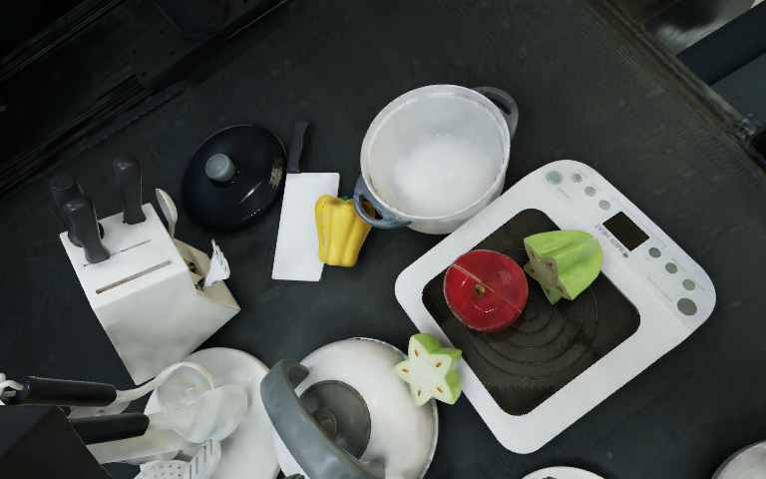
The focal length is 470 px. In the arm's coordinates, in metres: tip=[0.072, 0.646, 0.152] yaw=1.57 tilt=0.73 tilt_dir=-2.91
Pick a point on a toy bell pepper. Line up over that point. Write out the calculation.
Toy bell pepper: at (343, 212)
Spot straight below the gripper: (477, 434)
Gap right in the picture ≈ -0.093 m
Gap up in the picture ≈ 0.167 m
Picture right, in the arm's axes = (cos(yaw), sin(yaw)) = (cos(1.57), sin(1.57)) = (0.001, 1.000)
Picture up, in the arm's axes = (-sin(yaw), cos(yaw)) = (-1.000, 0.001)
Move = gap right × picture right + gap up × picture up = -0.093 × (0.001, 1.000) + 0.167 × (-1.000, 0.001) = (-0.167, -0.093) m
Target = tip + move = (0.072, 0.646) + (-0.167, -0.093) = (-0.095, 0.553) m
Length of the move = √((-0.167)² + (-0.093)²) = 0.191 m
Already lined up (within 0.02 m)? 0.191 ≥ 0.02, so no
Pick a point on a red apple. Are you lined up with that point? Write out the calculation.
Red apple: at (479, 262)
Spot straight below the gripper: (477, 434)
Gap right in the picture ≈ 0.014 m
Gap up in the picture ≈ 0.107 m
Picture right, in the arm's axes = (cos(yaw), sin(yaw)) = (cos(1.57), sin(1.57)) = (0.001, 1.000)
Picture up, in the arm's axes = (-sin(yaw), cos(yaw)) = (-1.000, 0.001)
Move = gap right × picture right + gap up × picture up = 0.014 × (0.001, 1.000) + 0.107 × (-1.000, 0.001) = (-0.107, 0.014) m
Target = tip + move = (0.072, 0.646) + (-0.107, 0.014) = (-0.035, 0.660) m
Length of the move = √((-0.107)² + 0.014²) = 0.108 m
Lined up (within 0.02 m)? 0.108 ≥ 0.02, so no
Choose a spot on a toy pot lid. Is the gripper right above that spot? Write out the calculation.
Toy pot lid: at (224, 182)
Spot straight below the gripper: (477, 434)
Gap right in the picture ≈ -0.228 m
Gap up in the picture ≈ 0.224 m
Picture right, in the arm's axes = (cos(yaw), sin(yaw)) = (cos(1.57), sin(1.57)) = (0.001, 1.000)
Picture up, in the arm's axes = (-sin(yaw), cos(yaw)) = (-1.000, 0.001)
Move = gap right × picture right + gap up × picture up = -0.228 × (0.001, 1.000) + 0.224 × (-1.000, 0.001) = (-0.224, -0.228) m
Target = tip + move = (0.072, 0.646) + (-0.224, -0.228) = (-0.152, 0.418) m
Length of the move = √((-0.224)² + (-0.228)²) = 0.320 m
Lined up (within 0.02 m)? 0.320 ≥ 0.02, so no
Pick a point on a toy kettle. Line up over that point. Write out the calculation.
Toy kettle: at (405, 454)
Spot straight below the gripper: (477, 434)
Gap right in the picture ≈ -0.043 m
Gap up in the picture ≈ -0.010 m
Picture right, in the arm's axes = (cos(yaw), sin(yaw)) = (cos(1.57), sin(1.57)) = (0.001, 1.000)
Picture up, in the arm's axes = (-sin(yaw), cos(yaw)) = (-1.000, 0.001)
Move = gap right × picture right + gap up × picture up = -0.043 × (0.001, 1.000) + (-0.010) × (-1.000, 0.001) = (0.010, -0.043) m
Target = tip + move = (0.072, 0.646) + (0.010, -0.043) = (0.082, 0.603) m
Length of the move = √(0.010² + (-0.043)²) = 0.044 m
Already lined up (within 0.02 m)? 0.044 ≥ 0.02, so no
